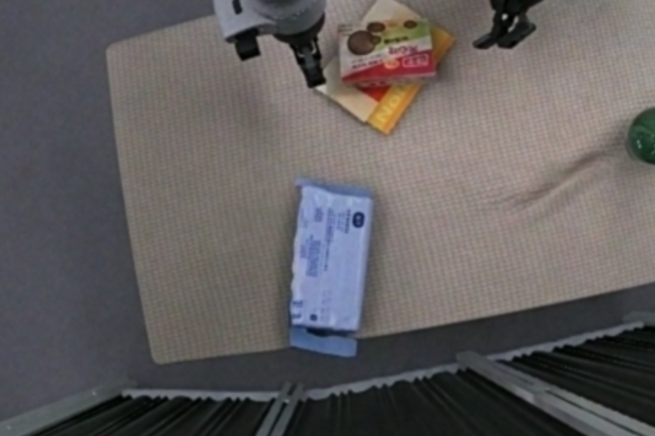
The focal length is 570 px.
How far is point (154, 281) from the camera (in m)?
0.911
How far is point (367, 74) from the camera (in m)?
0.834
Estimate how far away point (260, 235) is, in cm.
90.1
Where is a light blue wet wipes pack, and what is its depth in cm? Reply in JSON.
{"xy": [339, 304], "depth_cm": 82.4}
